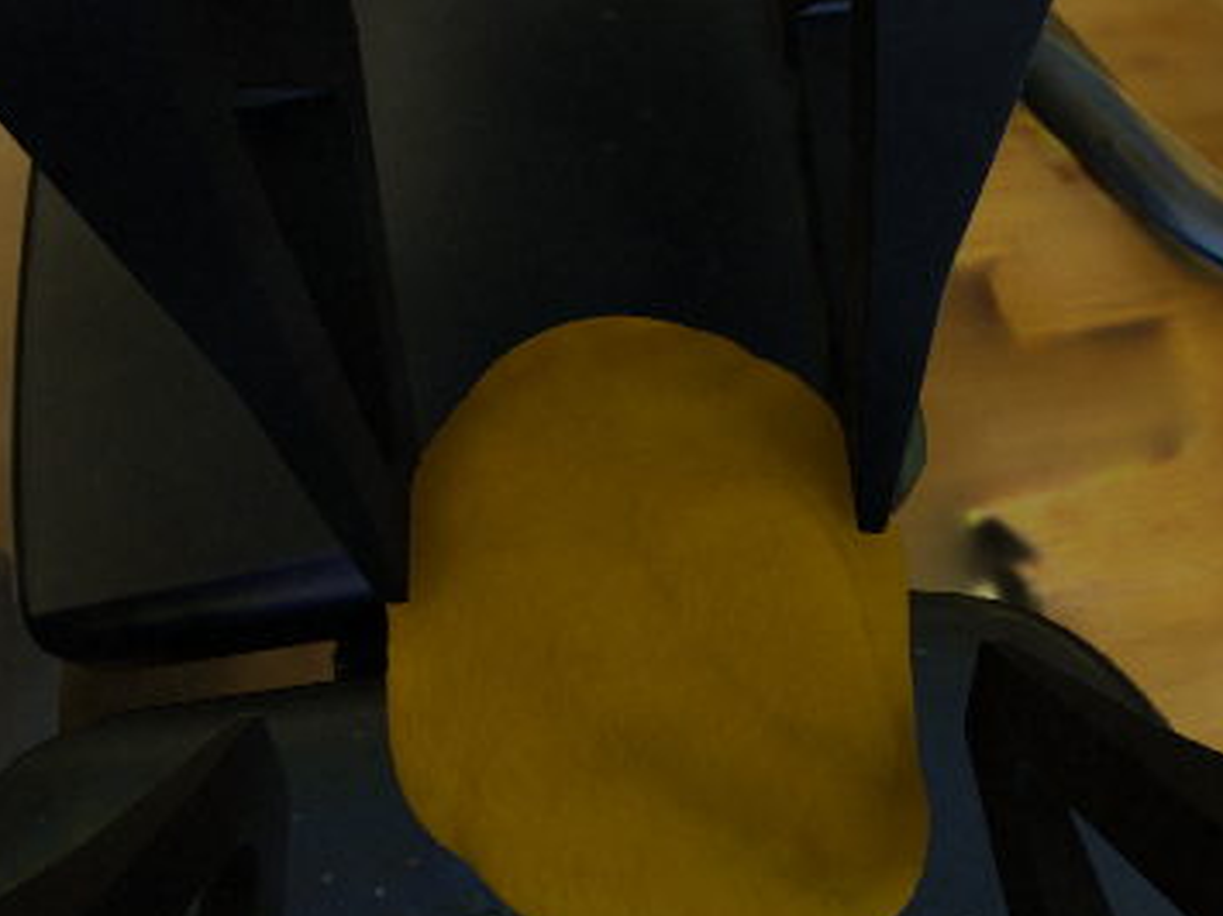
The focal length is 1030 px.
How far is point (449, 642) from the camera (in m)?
0.114
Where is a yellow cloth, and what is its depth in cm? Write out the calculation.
Location: (601, 507)
Opposite edges: (389, 647), (909, 647)
Size in the image = 909 - 389 = 520 px
Actual size ≈ 5.9 cm
Distance from the camera = focal length * actual size / size in the image = 1030 * 5.9 / 520 = 11.7 cm
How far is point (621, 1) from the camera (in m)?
0.265
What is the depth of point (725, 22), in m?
0.261
